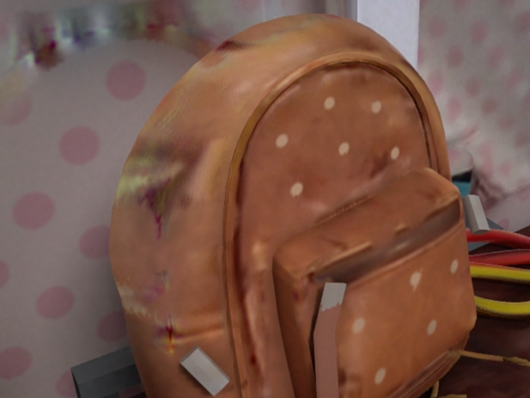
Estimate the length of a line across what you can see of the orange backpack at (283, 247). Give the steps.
Real size ≈ 21.0 cm
Edges: (135, 365), (442, 123)
Apparent size = sqrt((442 - 135)^2 + (365 - 123)^2) = 391 px
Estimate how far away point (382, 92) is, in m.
0.370
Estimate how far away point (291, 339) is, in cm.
33.7
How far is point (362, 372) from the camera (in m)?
0.349
